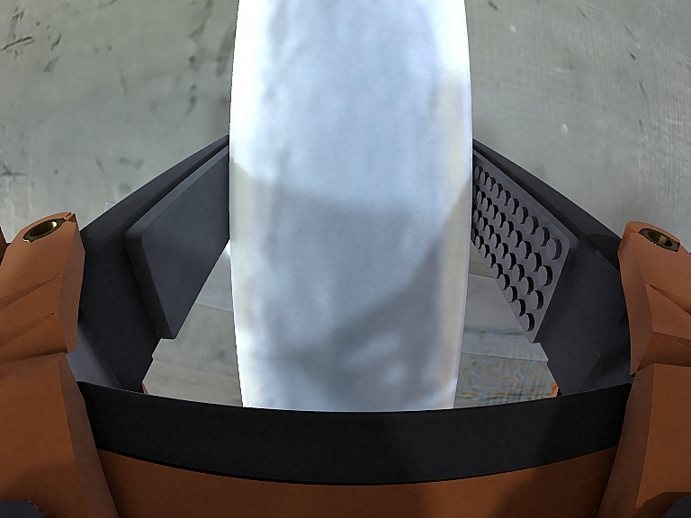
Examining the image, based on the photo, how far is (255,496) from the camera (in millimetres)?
16

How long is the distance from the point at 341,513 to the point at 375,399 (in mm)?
79

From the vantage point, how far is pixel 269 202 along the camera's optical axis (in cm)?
8.2

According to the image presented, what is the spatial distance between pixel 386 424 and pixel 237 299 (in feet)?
0.234

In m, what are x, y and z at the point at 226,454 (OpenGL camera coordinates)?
(-0.007, -0.012, -0.018)

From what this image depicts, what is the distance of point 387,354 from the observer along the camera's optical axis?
0.287 ft

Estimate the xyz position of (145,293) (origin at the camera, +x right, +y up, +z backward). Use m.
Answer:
(-0.031, -0.005, -0.049)

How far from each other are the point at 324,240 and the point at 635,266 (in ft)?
0.213

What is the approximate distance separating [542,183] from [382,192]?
0.117 feet

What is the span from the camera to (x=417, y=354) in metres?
0.088

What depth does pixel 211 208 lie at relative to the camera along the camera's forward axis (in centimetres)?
7.1

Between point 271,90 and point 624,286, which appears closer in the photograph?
point 624,286

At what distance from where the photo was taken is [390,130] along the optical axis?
79 millimetres

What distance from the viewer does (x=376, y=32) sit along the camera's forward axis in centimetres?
7.4

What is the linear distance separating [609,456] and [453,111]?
0.078 metres

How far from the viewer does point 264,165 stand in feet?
0.263

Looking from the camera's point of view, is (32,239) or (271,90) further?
(271,90)

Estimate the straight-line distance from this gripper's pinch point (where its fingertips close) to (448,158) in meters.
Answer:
0.036

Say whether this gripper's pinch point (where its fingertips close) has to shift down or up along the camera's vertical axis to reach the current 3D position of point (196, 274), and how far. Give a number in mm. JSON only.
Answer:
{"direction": "down", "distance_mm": 33}

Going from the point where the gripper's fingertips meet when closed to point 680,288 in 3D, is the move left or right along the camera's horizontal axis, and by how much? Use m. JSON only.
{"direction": "right", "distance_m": 0.031}

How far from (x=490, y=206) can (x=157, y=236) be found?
64 millimetres

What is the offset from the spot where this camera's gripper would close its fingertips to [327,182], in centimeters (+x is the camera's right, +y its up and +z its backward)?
(-0.6, -1.2, 2.7)

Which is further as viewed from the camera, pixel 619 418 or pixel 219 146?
pixel 219 146

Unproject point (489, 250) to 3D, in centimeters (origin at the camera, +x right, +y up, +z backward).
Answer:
(3.2, 0.2, -7.4)

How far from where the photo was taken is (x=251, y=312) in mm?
86
